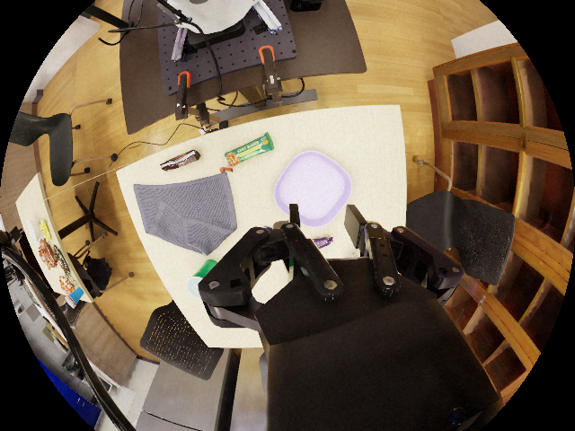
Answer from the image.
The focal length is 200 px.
Operator: I want to know how far the purple container @ (323,179) is from the camera. Answer in centimetres. A rough figure will do. Reply in plain English.
Robot: Its depth is about 51 cm.
Operator: I want to know how far the black chair @ (160,311) is from the camera. Answer in centimetres. A rough figure will do. Reply in plain English.
Robot: Its depth is about 86 cm.
Operator: I want to know how far the dark gray towel @ (199,201) is from the camera. Answer in centimetres. A rough figure will do. Reply in plain English.
Robot: Its depth is about 53 cm.
Operator: I want to know how far the point at (452,131) is from the camera. Answer in centimetres. A rough figure will do. Reply in plain English.
Robot: Its depth is about 85 cm.
Operator: I want to know how far the green snack package @ (240,154) is from the camera. Answer in centimetres. A rough figure will do. Reply in plain English.
Robot: Its depth is about 46 cm.
